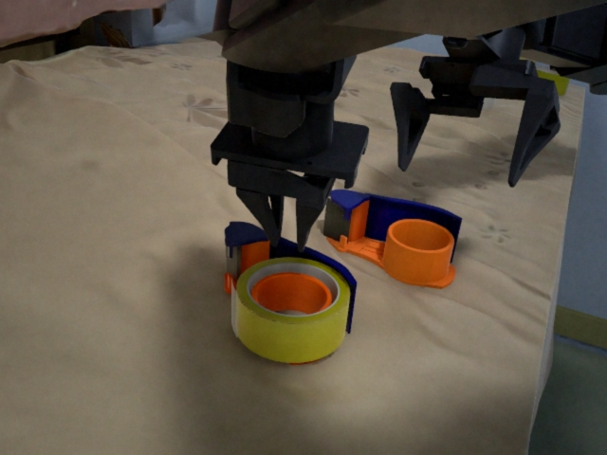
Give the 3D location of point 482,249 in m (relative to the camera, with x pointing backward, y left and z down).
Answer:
(-0.703, -0.209, 0.026)

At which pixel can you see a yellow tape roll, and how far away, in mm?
(318,340), 490 mm

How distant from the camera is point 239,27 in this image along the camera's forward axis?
28.5cm

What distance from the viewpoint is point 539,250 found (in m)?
0.71

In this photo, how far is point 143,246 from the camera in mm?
638

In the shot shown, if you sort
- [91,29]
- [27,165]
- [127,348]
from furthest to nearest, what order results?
[91,29] > [27,165] > [127,348]

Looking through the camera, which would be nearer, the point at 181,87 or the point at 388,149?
the point at 388,149

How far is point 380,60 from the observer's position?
1.46 meters

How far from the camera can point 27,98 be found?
2.990 ft

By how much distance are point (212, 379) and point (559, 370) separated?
146.8 centimetres

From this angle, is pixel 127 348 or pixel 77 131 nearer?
pixel 127 348

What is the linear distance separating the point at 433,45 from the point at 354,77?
0.40 metres

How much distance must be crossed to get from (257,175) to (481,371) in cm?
26.0

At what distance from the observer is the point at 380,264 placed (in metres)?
0.65

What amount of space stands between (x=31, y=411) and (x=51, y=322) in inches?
4.19

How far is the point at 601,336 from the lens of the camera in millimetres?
1731

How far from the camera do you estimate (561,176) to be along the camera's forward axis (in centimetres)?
93.0

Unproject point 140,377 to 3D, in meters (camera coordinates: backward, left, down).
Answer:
(-0.477, 0.129, 0.119)
